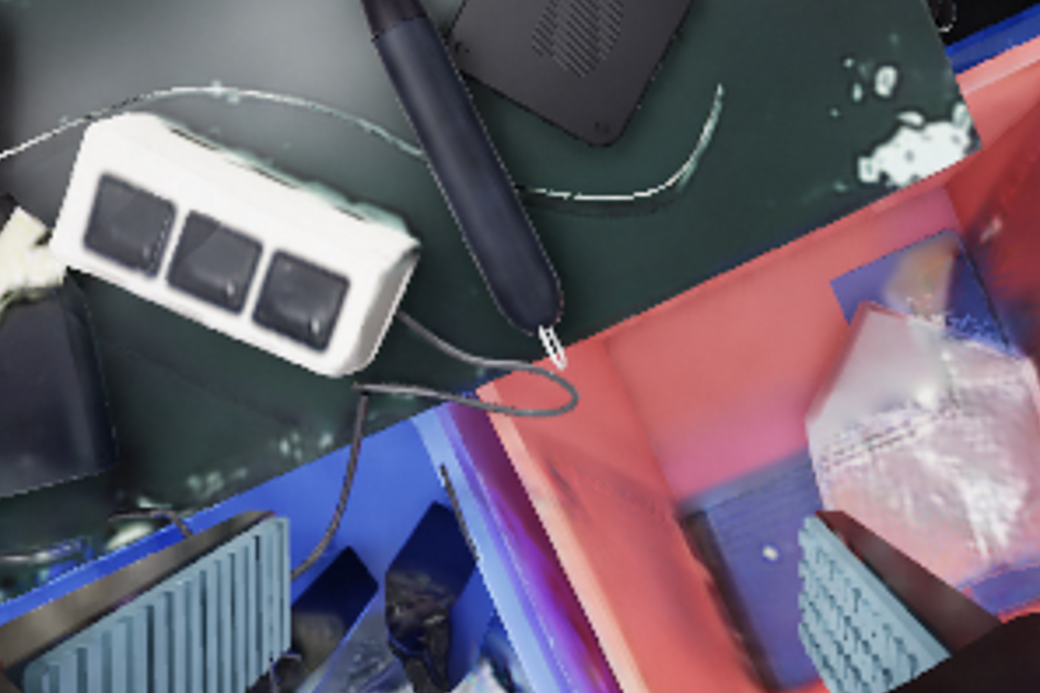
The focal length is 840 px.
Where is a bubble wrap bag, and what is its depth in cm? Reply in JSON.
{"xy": [922, 435], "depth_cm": 80.8}
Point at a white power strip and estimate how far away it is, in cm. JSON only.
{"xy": [299, 295], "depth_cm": 42.9}
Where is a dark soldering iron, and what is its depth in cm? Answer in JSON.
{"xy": [498, 215], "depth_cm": 43.0}
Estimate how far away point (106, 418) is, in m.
0.49
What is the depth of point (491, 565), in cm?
56.8
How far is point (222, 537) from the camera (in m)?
0.12
